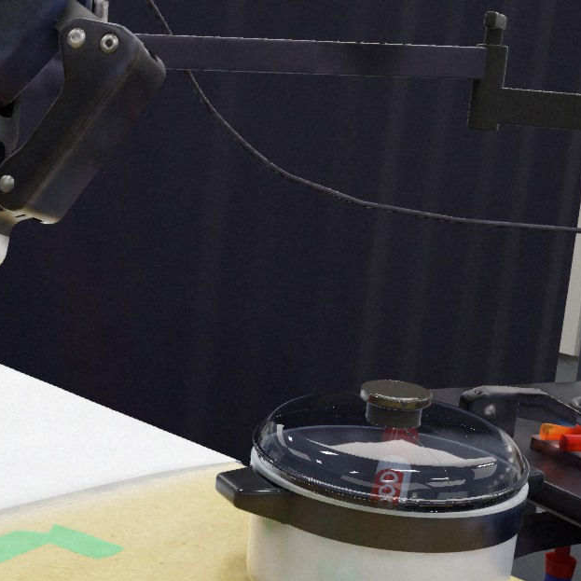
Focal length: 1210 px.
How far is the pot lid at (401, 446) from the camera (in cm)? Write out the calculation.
Real size ≈ 11.8 cm
Edge pixels: (260, 423), (529, 468)
Size in pixels = √((529 - 260)² + (468 - 423)²) = 273 px
Depth = focal length · real size / size in pixels = 1210 · 11.8 / 273 = 52.3 cm
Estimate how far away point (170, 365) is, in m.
1.932
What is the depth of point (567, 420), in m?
0.752
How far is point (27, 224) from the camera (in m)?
1.721
